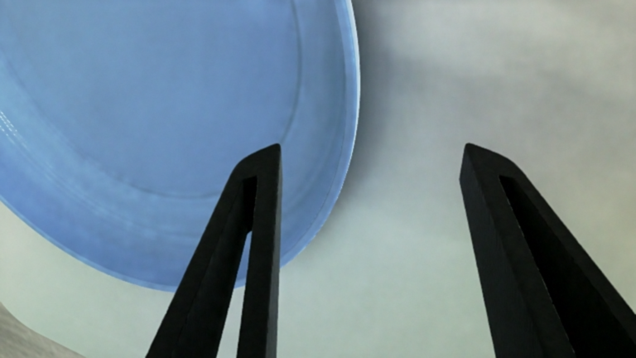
Q1. Tell me how far into the scene the surface at (245, 121) sits, measured from the camera. Report lengths in meters. Round it. Just the number.
A1. 0.23

Q2. Is the distance from the camera to the surface at (633, 153) smaller than the distance from the camera to the surface at (55, 134)? True or false?
A2. true

Q3. Looking at this photo, what's the depth of the surface at (511, 45) (meters)? Round it. Just the number.
A3. 0.18

Q4. What distance is the surface at (26, 156) from the camera at (meters)? Round it. Just the number.
A4. 0.28

Q5. What depth does the camera see the surface at (484, 308) at (meters)? Round it. Just the number.
A5. 0.23

Q6. Work out how far the surface at (57, 77) is from the surface at (26, 156). Report lengths in meters. Round it. Just the number.
A6. 0.04

Q7. distance from camera to the surface at (57, 77) (meters)? Round it. Just the number.
A7. 0.26

